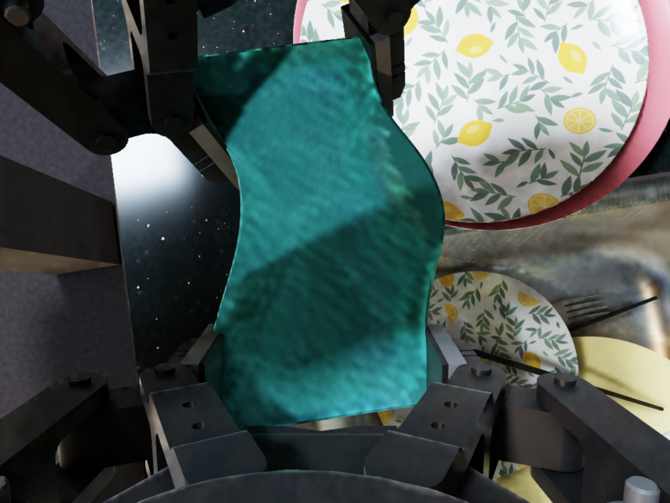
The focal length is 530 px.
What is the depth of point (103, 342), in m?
1.15
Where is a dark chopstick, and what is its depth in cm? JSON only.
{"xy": [529, 369], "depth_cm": 51.1}
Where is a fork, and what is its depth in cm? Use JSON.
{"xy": [562, 312], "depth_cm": 54.3}
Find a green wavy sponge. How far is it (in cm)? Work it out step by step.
Pixel: (350, 298)
Edge pixels: (310, 42), (340, 417)
Size in the image = sqrt((340 - 310)^2 + (417 - 42)^2) = 376 px
Real size: about 11.7 cm
Distance = focal length * real size / size in the image = 530 * 11.7 / 376 = 16.5 cm
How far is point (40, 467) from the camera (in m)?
0.10
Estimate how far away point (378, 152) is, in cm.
17.0
